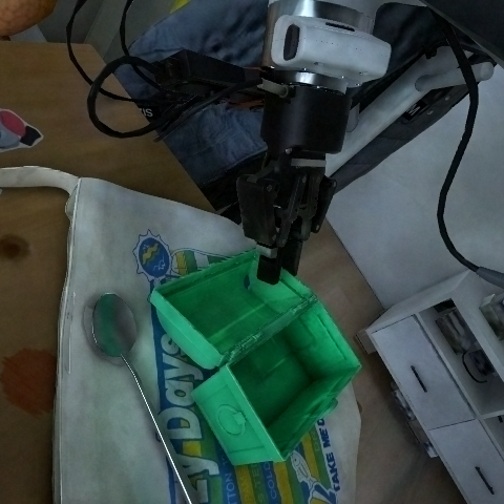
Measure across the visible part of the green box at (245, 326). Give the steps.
Actual size ≈ 16.1 cm
Endpoints: (209, 264), (307, 433)
Size in pixels = √((307 - 209)² + (433 - 264)²) = 195 px
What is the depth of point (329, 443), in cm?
39.5
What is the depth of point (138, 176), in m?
0.403
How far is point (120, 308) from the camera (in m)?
0.308
